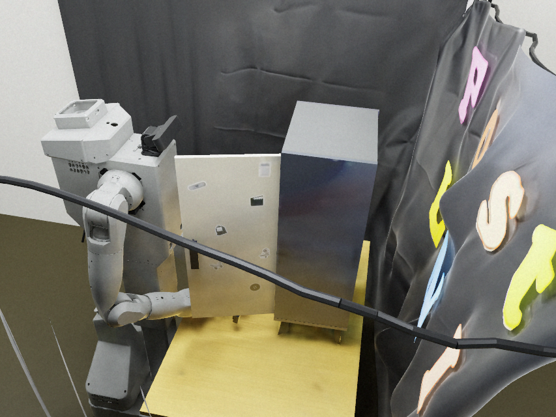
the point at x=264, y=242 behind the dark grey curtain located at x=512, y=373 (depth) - 0.8 meters
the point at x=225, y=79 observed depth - 2.7 meters
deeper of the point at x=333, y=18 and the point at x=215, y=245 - the point at x=333, y=18
